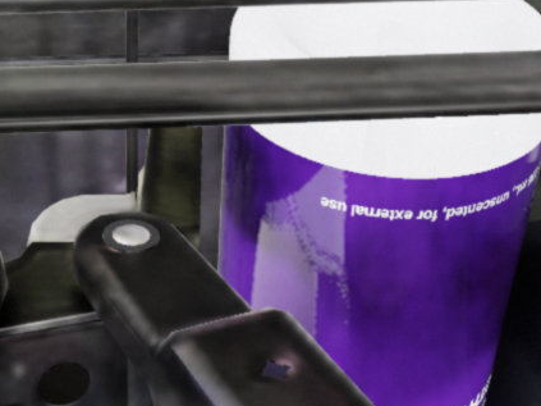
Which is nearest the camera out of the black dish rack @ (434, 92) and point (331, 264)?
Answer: The black dish rack @ (434, 92)
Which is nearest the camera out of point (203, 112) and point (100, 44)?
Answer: Point (203, 112)
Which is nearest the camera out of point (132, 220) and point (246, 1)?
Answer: Point (132, 220)
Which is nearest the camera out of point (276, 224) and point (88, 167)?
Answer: Point (276, 224)
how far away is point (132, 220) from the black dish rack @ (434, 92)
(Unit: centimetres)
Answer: 3.5 cm
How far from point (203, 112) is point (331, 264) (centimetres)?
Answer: 6.3 cm
